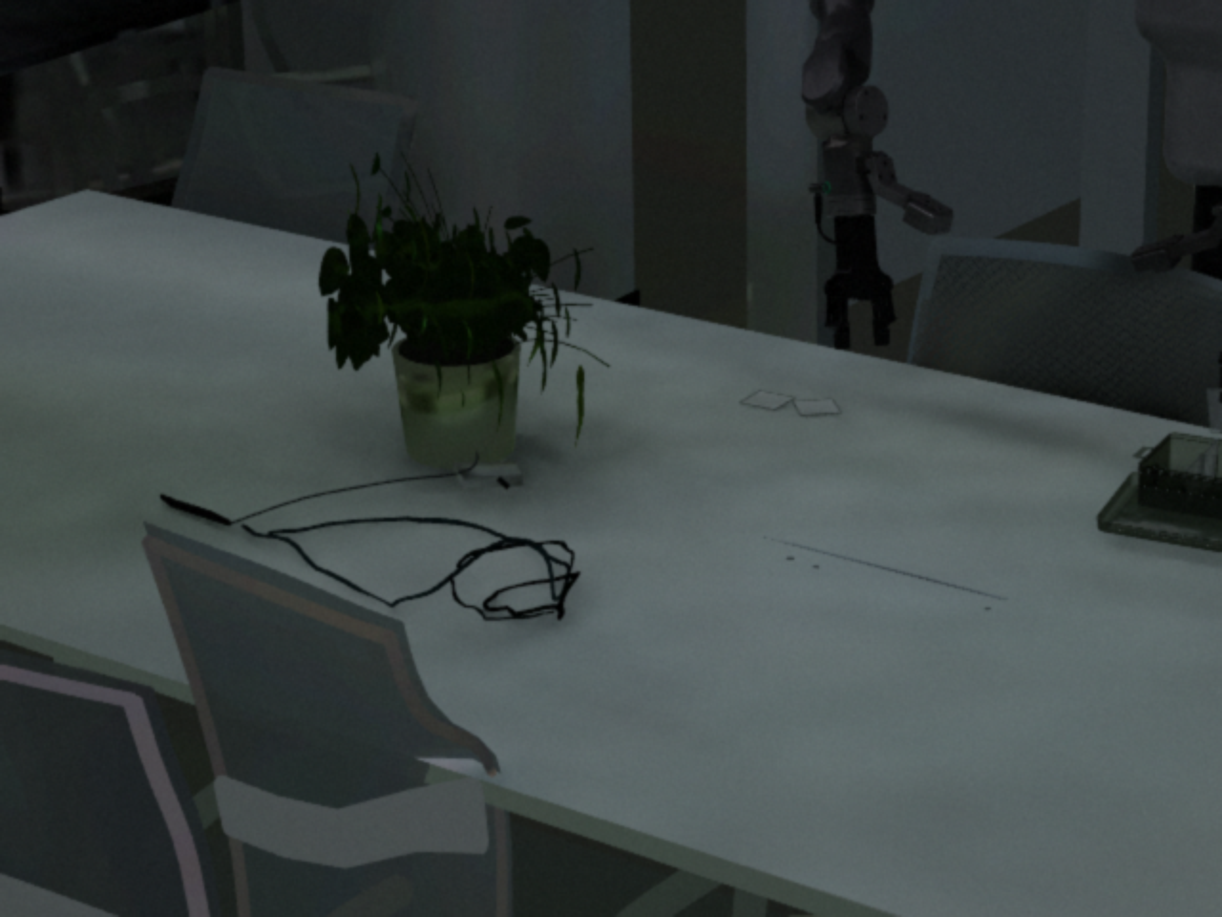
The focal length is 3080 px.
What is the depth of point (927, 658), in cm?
291.0
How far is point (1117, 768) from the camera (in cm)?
268.6
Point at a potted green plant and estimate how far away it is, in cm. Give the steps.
Pixel: (443, 297)
Edge pixels: (408, 454), (492, 228)
Apparent size = sqrt((492 - 408)**2 + (454 - 228)**2) = 241 px
Real size ~ 26.7 cm
Distance = focal length * real size / apparent size = 3080 * 26.7 / 241 = 341.2 cm
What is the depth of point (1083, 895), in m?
2.476
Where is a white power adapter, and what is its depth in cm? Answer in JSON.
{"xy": [484, 478], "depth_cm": 334.1}
